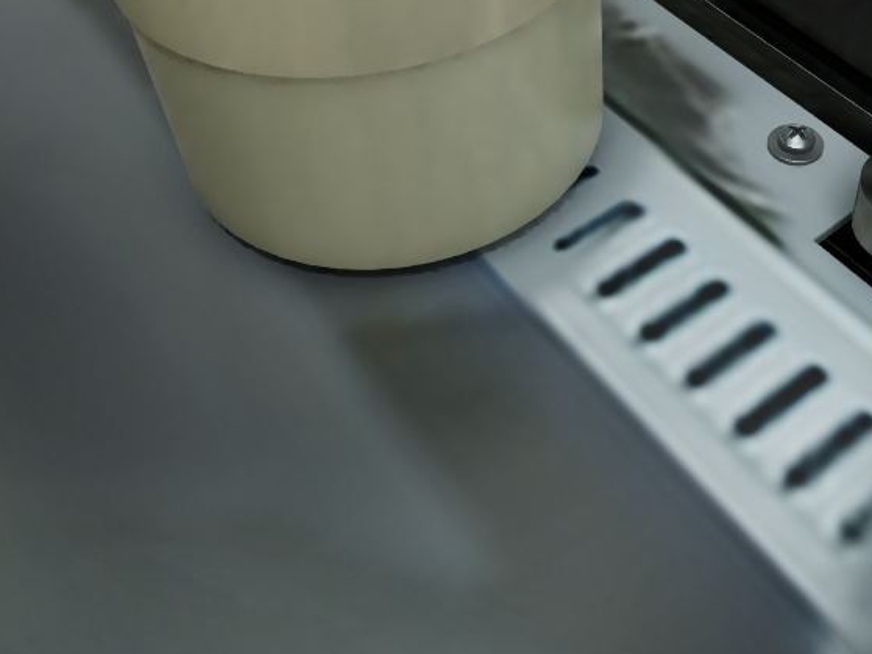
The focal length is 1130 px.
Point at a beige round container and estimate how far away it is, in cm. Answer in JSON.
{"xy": [528, 110], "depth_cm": 17.7}
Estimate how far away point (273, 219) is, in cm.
18.2
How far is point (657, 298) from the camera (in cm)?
18.5
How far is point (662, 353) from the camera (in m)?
0.177
